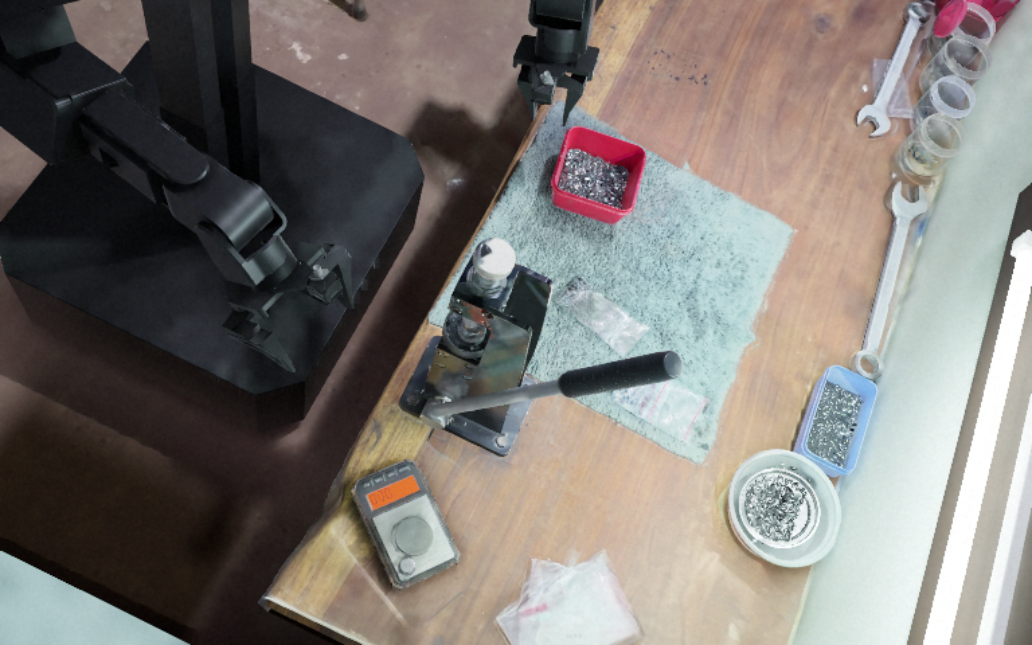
Operator: Not the pixel distance, the real one: how far is the black lever press seen at x=479, y=362 from the digital scale seen at x=406, y=509 (meters)? A rough figure will do. Tell me briefly.
Robot: The distance is about 0.2 m.
Operator: Would the digital scale seen at x=406, y=509 make it through a 0.1 m-wide passage? True or false?
Robot: true
Operator: How wide is the round whitish container seen at x=792, y=509 where the fingers would close on it (meters)? A rough figure will do. Tell me briefly.
Robot: My estimate is 0.1 m.
Operator: What's the camera depth reading for the round whitish container seen at x=792, y=509 (meters)? A rough figure will do. Tell me briefly.
Robot: I'd estimate 1.3 m.
